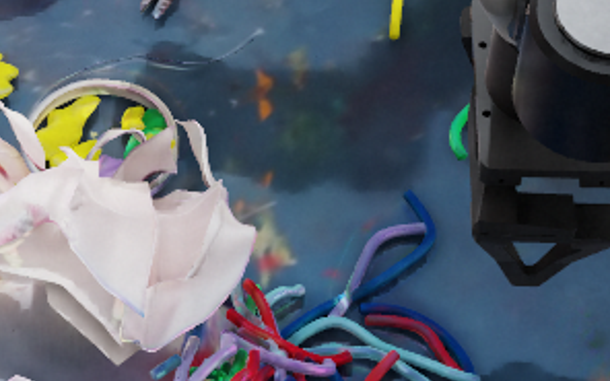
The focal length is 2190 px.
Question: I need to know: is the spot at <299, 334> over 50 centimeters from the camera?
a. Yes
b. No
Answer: a

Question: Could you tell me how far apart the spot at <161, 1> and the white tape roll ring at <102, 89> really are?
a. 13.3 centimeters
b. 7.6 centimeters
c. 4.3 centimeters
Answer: b

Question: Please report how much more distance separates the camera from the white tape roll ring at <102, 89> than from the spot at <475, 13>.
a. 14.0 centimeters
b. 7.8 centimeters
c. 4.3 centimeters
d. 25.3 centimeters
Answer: d

